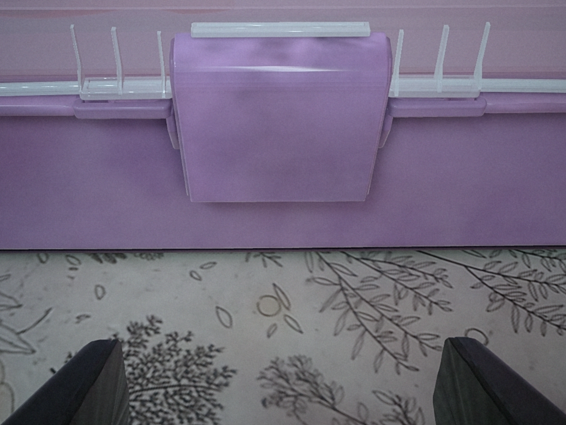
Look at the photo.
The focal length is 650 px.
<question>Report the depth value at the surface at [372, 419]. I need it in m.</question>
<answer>0.177</answer>
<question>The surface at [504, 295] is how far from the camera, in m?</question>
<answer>0.204</answer>
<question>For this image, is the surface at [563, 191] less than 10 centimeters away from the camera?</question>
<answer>no</answer>
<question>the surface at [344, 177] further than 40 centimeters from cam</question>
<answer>no</answer>
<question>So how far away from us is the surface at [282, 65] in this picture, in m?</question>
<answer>0.139</answer>
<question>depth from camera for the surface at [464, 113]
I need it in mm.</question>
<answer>152</answer>
